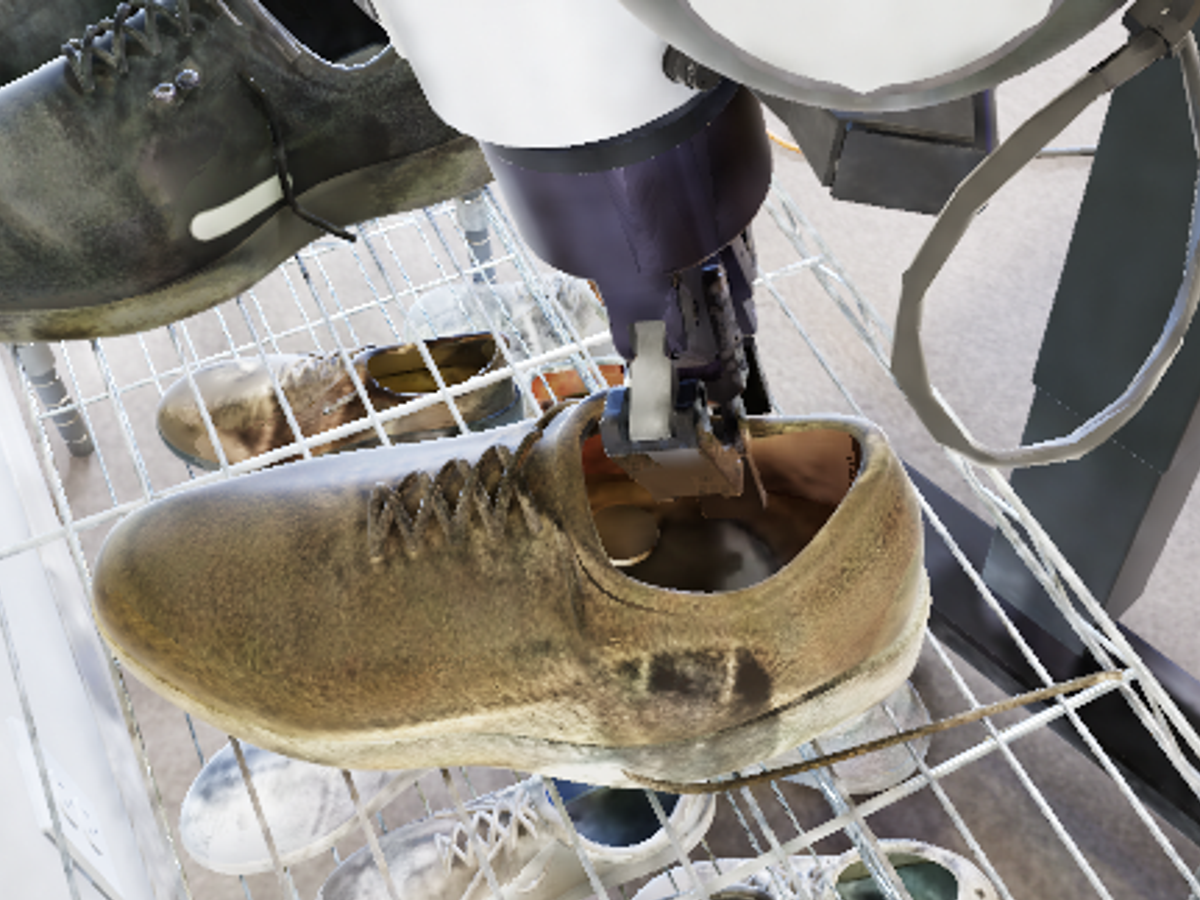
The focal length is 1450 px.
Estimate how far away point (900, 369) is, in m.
0.227
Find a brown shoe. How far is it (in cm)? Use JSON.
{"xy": [449, 611], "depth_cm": 46.1}
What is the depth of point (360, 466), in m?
0.495
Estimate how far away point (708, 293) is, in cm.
41.8
